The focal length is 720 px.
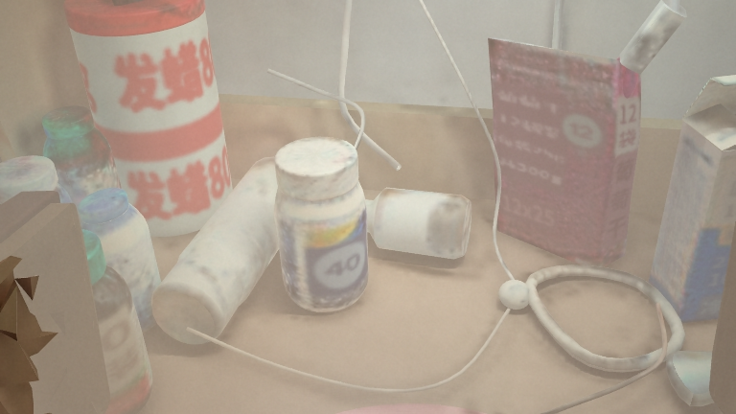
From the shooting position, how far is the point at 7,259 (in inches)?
2.14

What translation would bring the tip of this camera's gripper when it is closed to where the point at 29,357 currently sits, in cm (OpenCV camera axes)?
(-3.0, 0.3, -1.3)

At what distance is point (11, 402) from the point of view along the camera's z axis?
0.177 feet

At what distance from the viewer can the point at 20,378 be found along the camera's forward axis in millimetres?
55

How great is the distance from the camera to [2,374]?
0.05 metres

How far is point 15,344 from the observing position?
5.5cm

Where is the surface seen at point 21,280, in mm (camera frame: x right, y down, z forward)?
(-27, 6, 56)

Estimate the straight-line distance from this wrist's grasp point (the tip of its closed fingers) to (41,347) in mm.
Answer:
33

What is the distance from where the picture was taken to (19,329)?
0.182ft

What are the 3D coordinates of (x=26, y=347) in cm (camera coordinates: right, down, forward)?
(-2.7, 1.1, 5.6)

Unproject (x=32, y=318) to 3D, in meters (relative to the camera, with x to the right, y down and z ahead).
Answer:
(-0.027, 0.009, 0.057)

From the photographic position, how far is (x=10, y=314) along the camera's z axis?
0.174ft

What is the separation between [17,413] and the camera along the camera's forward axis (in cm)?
5.5

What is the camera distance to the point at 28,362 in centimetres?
5.6
